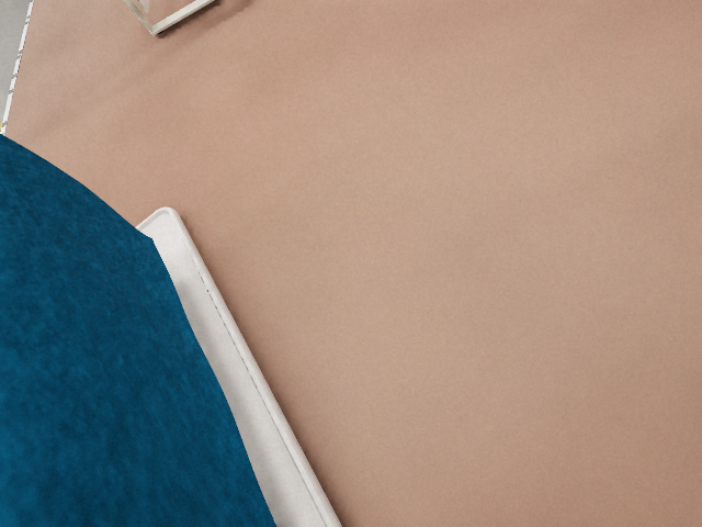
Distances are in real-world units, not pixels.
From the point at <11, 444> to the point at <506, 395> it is six inches.
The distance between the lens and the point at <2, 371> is five inches.
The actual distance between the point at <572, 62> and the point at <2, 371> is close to ten inches.
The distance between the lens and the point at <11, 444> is four inches.
